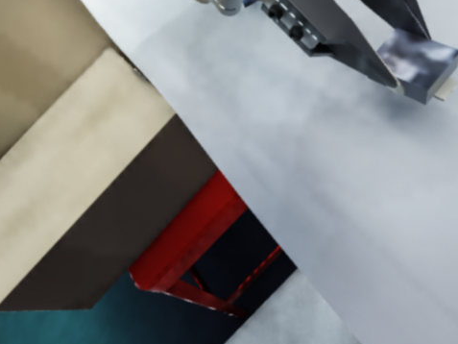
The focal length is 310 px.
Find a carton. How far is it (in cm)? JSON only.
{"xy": [62, 210], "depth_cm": 46.2}
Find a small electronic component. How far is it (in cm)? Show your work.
Location: (401, 52)
Edges: (407, 96), (428, 38)
Span in the image = √((428 − 407)² + (96 − 38)²) = 62 px
Physical span ≈ 2.2 cm
Depth = focal length × physical span / span in the image = 310 × 2.2 / 62 = 11.0 cm
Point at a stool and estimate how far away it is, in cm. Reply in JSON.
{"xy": [212, 220], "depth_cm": 55.6}
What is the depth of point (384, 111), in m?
0.148
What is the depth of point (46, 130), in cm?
55.5
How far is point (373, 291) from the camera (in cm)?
12.3
